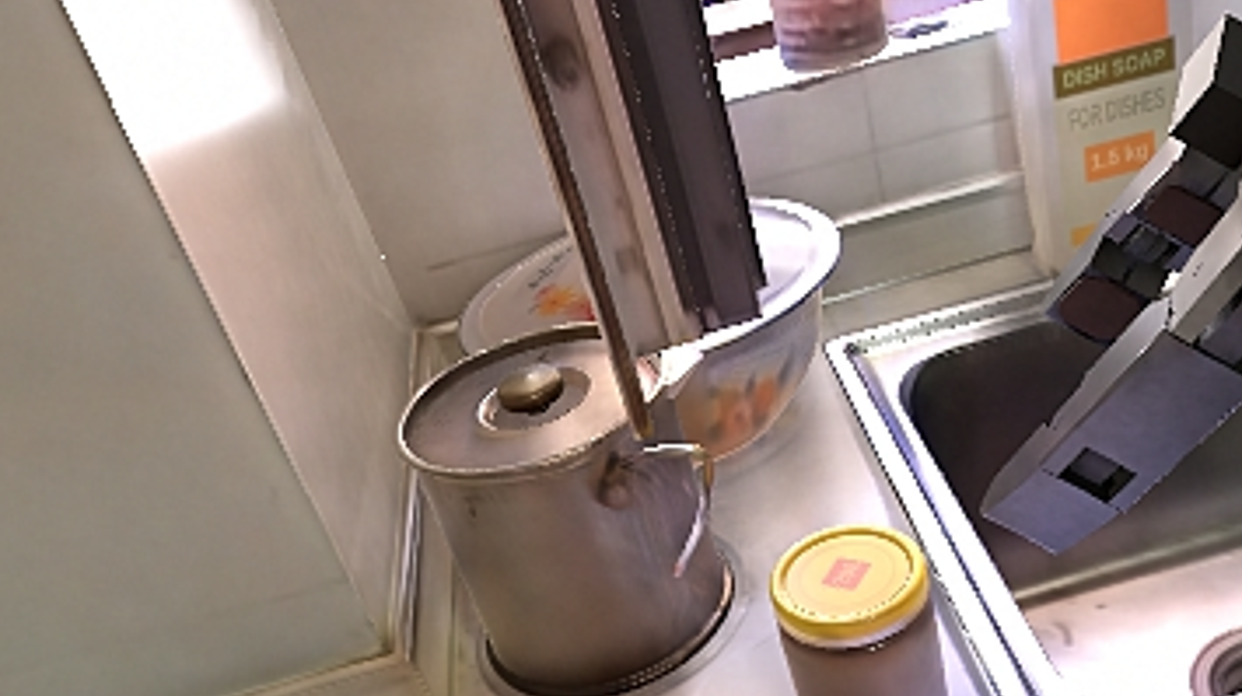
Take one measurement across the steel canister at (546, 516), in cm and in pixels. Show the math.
Actual size ≈ 13.1 cm
Edge pixels: (441, 532), (713, 493)
Size in pixels = √((713 - 441)² + (532 - 493)²) = 275 px
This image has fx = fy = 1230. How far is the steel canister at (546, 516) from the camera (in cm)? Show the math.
Distance = focal length · actual size / size in pixels = 1230 · 13.1 / 275 = 58.6 cm
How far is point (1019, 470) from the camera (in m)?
0.45
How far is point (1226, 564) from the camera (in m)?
0.90
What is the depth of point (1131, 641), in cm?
86.3
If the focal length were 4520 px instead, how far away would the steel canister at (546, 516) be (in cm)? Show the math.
Distance = focal length · actual size / size in pixels = 4520 · 13.1 / 275 = 215.3 cm
